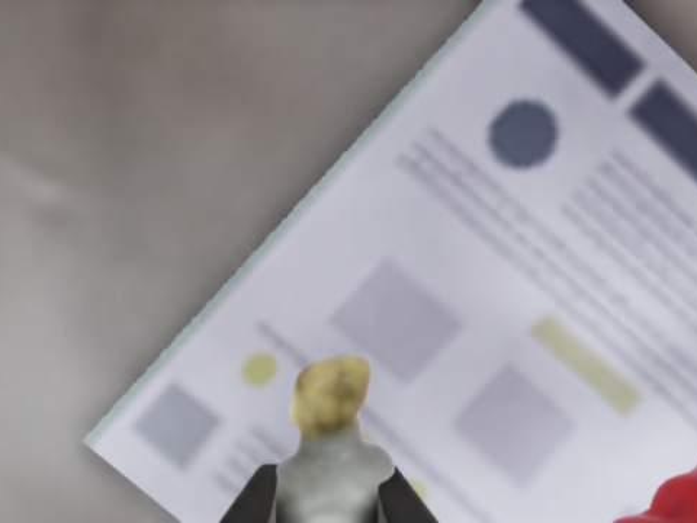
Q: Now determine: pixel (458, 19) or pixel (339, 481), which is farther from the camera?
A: Pixel (458, 19)
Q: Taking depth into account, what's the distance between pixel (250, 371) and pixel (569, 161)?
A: 7.8 cm
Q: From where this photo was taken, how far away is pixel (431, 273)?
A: 14.5 cm
